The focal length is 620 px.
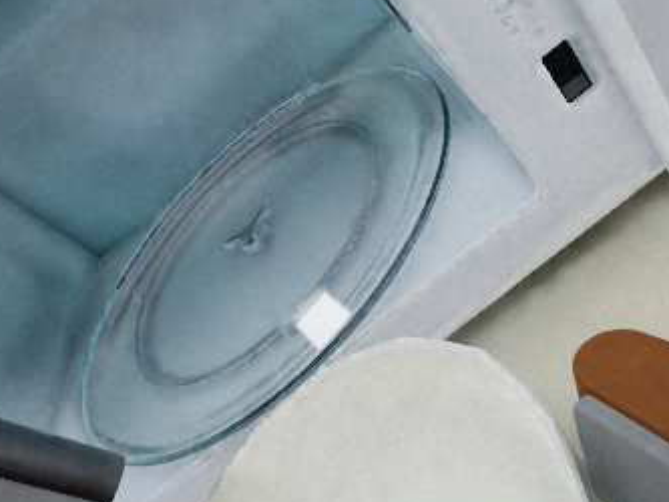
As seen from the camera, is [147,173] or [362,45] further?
[147,173]

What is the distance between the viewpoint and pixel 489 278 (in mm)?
245

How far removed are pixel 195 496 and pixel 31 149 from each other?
0.900 feet

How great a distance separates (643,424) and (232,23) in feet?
1.306

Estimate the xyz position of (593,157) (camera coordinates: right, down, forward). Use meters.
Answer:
(0.098, -0.035, 0.219)

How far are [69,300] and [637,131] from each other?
0.373 m

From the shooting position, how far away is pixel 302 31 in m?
0.426

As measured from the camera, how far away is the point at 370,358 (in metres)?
0.146

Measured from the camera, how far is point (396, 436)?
16.0 cm

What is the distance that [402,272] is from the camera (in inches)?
10.02

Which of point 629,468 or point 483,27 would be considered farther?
point 483,27

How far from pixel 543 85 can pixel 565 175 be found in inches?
1.56

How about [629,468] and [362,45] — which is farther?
[362,45]

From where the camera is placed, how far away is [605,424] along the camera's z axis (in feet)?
0.298

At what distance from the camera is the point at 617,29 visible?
0.544ft

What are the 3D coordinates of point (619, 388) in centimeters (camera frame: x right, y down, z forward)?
(4.4, 2.1, 9.3)

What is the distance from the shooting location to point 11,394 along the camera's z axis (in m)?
0.382

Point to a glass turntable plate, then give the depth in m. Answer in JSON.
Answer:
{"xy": [228, 266], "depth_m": 0.340}
